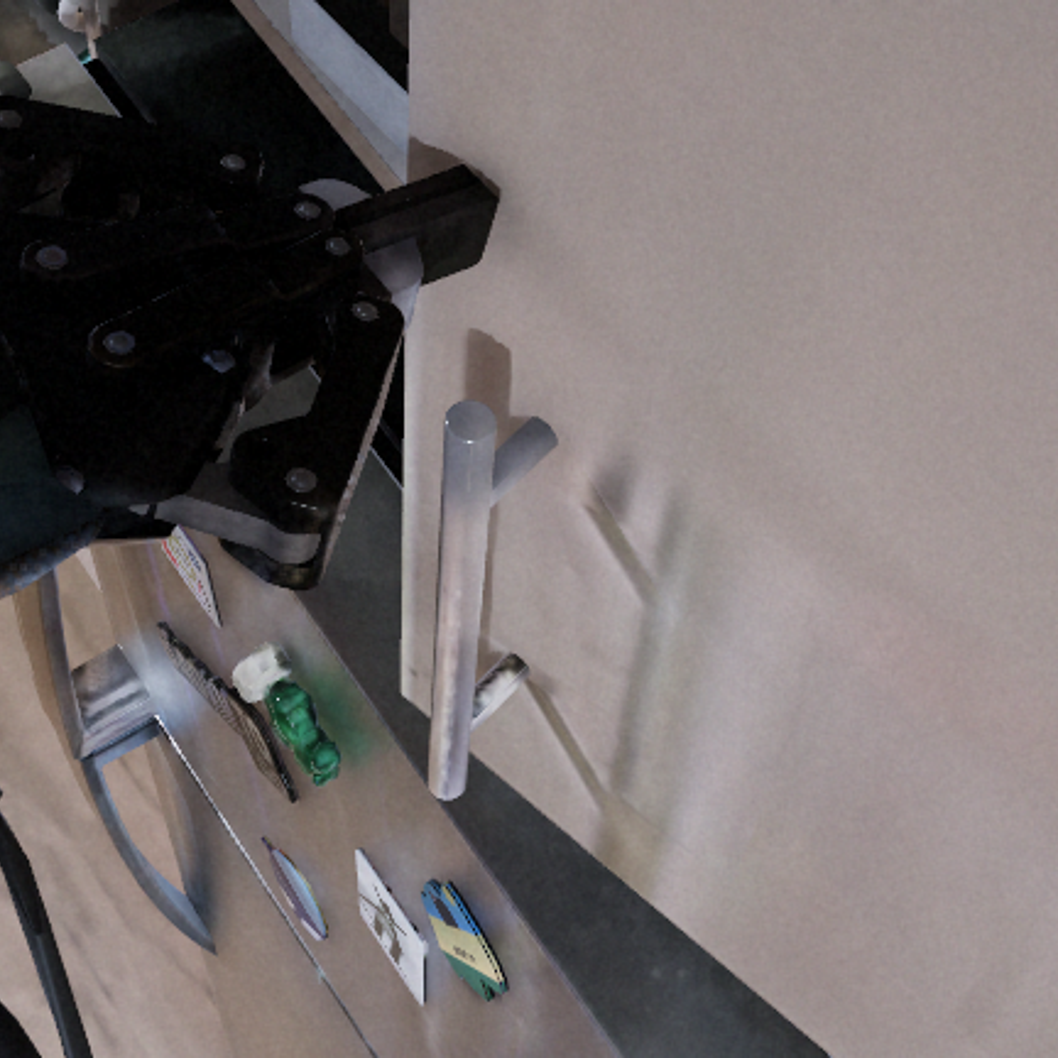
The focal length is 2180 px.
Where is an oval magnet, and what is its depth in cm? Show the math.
Pixel: (282, 863)
Opposite edges: (275, 847), (321, 939)
Size in the image = √((321 − 275)² + (939 − 847)²) = 103 px
Actual size ≈ 5.8 cm
Depth = focal length × actual size ÷ size in the image = 2180 × 5.8 ÷ 103 = 122.8 cm
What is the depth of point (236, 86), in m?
0.966
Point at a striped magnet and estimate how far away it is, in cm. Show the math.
Pixel: (473, 946)
Opposite edges: (428, 879), (494, 997)
Size in the image = √((494 − 428)² + (997 − 879)²) = 135 px
Actual size ≈ 5.7 cm
Depth = focal length × actual size ÷ size in the image = 2180 × 5.7 ÷ 135 = 92.0 cm
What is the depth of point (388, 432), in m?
0.880
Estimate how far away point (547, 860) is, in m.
0.779
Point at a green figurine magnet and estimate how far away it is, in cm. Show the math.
Pixel: (314, 757)
Opposite edges: (250, 651), (325, 786)
Size in the image = √((325 − 250)² + (786 − 651)²) = 154 px
Actual size ≈ 6.4 cm
Depth = focal length × actual size ÷ size in the image = 2180 × 6.4 ÷ 154 = 90.6 cm
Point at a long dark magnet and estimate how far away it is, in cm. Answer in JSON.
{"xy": [265, 750], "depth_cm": 103.0}
